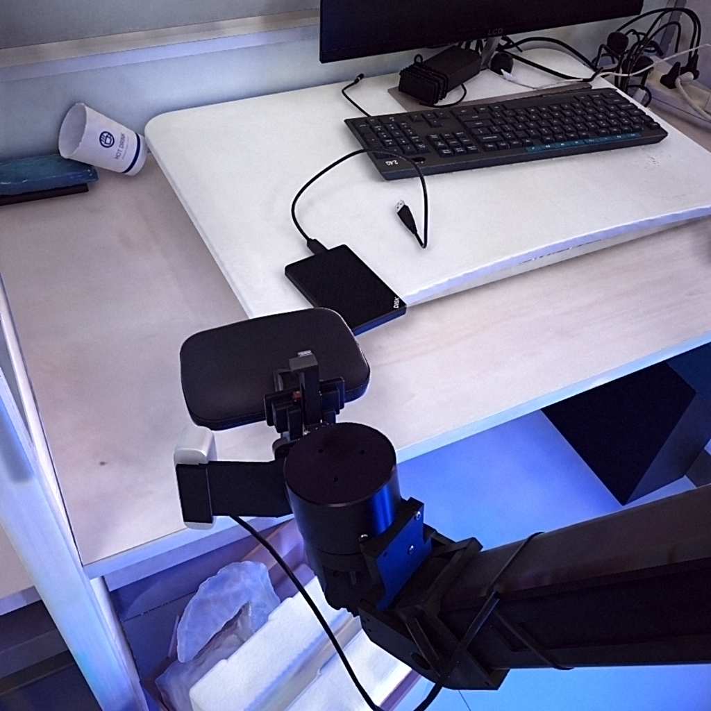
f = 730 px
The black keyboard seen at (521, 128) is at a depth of 99.8 centimetres.
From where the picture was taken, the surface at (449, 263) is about 82.2 centimetres away.
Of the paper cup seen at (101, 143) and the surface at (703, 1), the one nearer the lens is the paper cup seen at (101, 143).
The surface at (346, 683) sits 77.8 centimetres from the camera.
